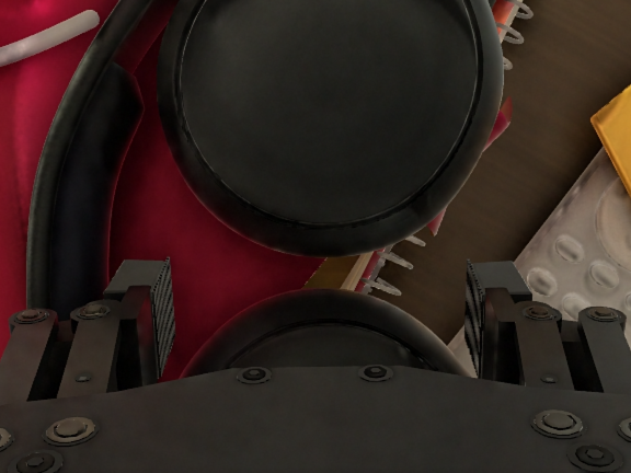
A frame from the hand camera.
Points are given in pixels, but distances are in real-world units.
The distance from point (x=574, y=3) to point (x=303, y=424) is 0.210 metres.
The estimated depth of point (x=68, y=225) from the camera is 0.186 metres.
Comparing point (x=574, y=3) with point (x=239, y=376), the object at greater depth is point (x=574, y=3).
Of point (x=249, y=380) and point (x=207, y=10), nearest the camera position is point (x=249, y=380).
